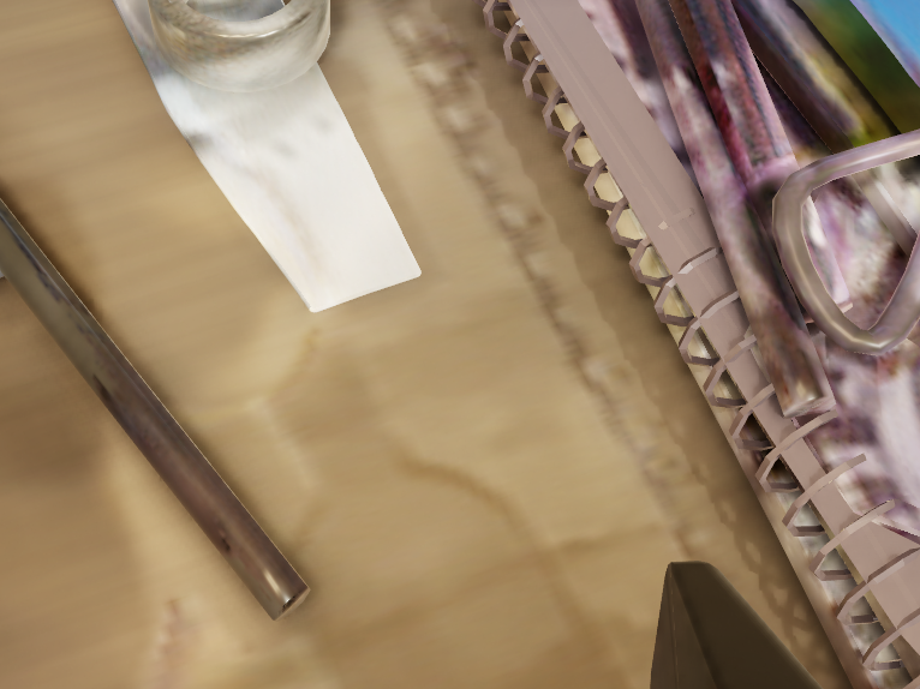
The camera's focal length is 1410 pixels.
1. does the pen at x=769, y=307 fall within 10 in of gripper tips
Yes
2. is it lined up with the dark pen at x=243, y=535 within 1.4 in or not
No
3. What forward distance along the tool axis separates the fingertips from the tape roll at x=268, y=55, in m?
Roughly 0.187 m.
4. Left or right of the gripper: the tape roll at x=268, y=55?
Left, no doubt.
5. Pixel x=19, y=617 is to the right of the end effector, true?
No
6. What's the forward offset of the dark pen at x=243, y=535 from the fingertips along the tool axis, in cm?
Looks like 9.7 cm.
